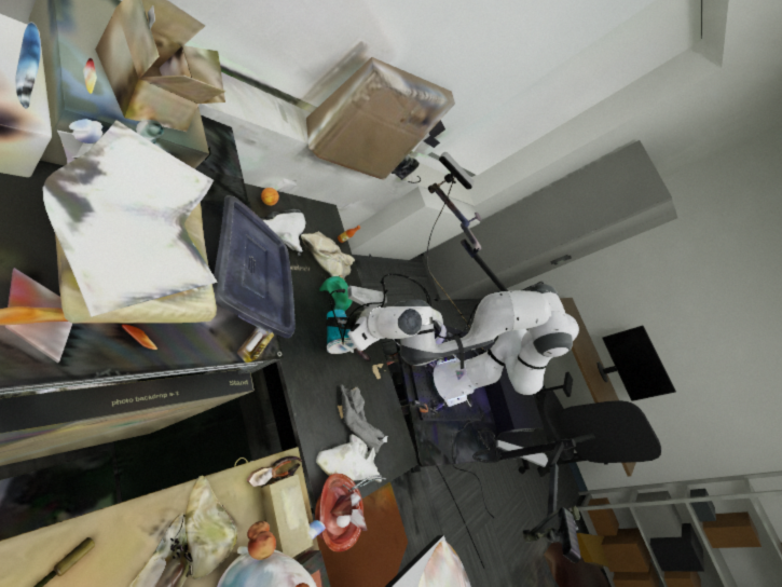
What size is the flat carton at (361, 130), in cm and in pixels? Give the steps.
Actual span: about 49.8 cm
Edge pixels: (332, 162), (414, 75)
Span in pixels = sqrt((414 - 332)^2 + (162 - 75)^2) = 120 px
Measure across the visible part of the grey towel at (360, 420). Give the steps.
Actual span: about 23.6 cm
Edge pixels: (340, 386), (378, 450)
Span in pixels = sqrt((378 - 340)^2 + (450 - 386)^2) = 74 px
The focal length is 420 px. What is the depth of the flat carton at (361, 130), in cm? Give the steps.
Depth = focal length * actual span / span in pixels = 420 * 49.8 / 120 = 174.3 cm
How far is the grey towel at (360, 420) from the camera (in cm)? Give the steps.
Depth = focal length * actual span / span in pixels = 420 * 23.6 / 74 = 133.9 cm
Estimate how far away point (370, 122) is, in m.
1.761
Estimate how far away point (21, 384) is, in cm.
70.2
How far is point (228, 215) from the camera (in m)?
1.108
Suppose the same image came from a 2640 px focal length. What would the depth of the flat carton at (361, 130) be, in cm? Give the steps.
Depth = focal length * actual span / span in pixels = 2640 * 49.8 / 120 = 1095.6 cm
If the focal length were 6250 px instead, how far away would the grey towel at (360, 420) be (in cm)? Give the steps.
Depth = focal length * actual span / span in pixels = 6250 * 23.6 / 74 = 1993.2 cm
